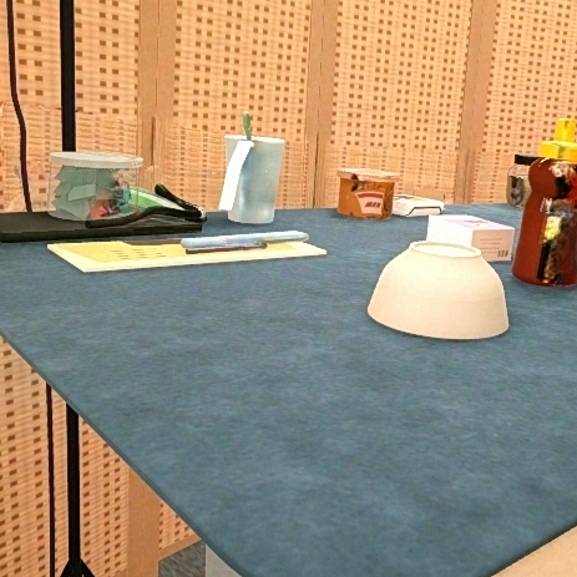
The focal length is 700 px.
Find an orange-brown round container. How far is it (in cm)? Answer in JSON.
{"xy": [367, 202], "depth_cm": 100.6}
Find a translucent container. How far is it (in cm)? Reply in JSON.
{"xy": [251, 200], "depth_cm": 88.9}
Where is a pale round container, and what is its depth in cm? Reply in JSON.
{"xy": [475, 293], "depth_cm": 51.6}
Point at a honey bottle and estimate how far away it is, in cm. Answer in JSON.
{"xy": [560, 221], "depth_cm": 68.3}
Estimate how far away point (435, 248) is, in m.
0.562
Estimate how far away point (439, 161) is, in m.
1.627
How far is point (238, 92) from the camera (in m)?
1.243
